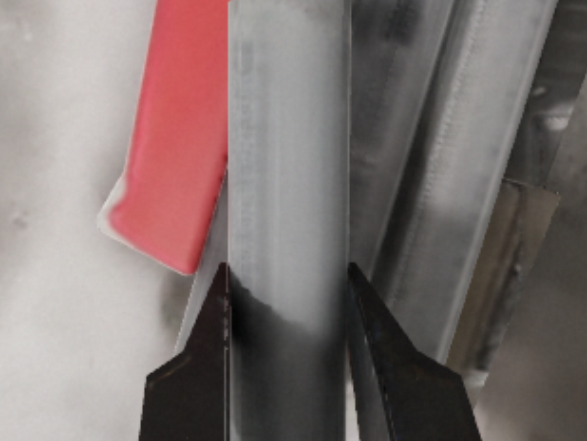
- distance from camera to the point at <424, 272> (centimeters)? Digits only.
= 18.6
- farther from camera: the point at <382, 97> than the point at <278, 67>?
= yes
- What's the distance from my viewpoint to the point at <378, 164> (centimeters)? Digits only.
= 18.3
- If I'm looking through this camera, how far away is the point at <468, 200> (centimeters)? Digits only.
= 18.5
